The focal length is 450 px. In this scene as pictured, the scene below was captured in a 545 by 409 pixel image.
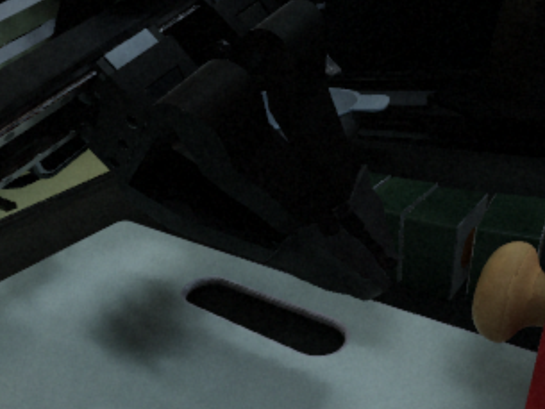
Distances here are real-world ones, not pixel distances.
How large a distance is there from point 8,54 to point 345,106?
11.48 inches

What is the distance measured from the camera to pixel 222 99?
97 mm

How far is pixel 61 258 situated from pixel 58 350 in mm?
88

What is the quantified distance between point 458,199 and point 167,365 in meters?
0.142

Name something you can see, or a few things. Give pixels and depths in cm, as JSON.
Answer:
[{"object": "green block", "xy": [438, 263], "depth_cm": 19.8}]

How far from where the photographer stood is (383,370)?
160 mm

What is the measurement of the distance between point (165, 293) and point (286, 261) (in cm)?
10.4

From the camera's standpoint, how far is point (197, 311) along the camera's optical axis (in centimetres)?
19.7

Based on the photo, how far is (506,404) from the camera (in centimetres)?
14.6

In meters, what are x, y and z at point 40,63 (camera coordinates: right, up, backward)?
(-0.049, 0.029, -0.090)

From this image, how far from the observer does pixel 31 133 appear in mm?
108

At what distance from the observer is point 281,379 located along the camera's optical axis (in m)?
0.158

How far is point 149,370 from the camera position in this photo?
163 mm

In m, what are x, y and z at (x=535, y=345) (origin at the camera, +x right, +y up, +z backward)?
(0.092, -0.053, -0.177)

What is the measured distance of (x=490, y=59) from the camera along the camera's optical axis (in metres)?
0.403
